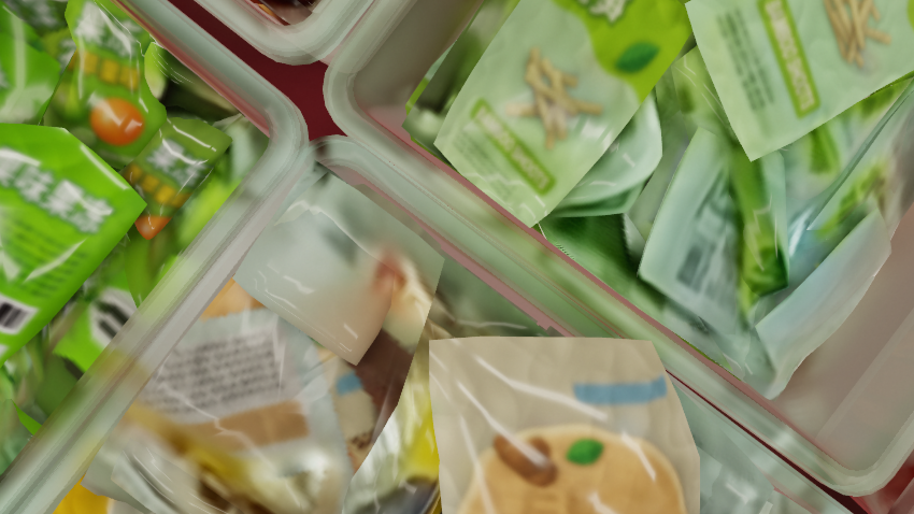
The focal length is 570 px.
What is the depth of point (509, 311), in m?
0.235
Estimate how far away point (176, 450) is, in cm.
20.6
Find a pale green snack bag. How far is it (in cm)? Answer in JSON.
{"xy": [775, 14], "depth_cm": 25.0}
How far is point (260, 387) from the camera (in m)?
0.203
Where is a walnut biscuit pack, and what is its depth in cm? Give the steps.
Position in the image: (527, 463)
Edge pixels: (438, 479), (699, 479)
Span in pixels = 699 - 438 = 261 px
Real span ≈ 9.3 cm
Distance = focal length · real span / span in pixels = 570 · 9.3 / 261 = 20.3 cm
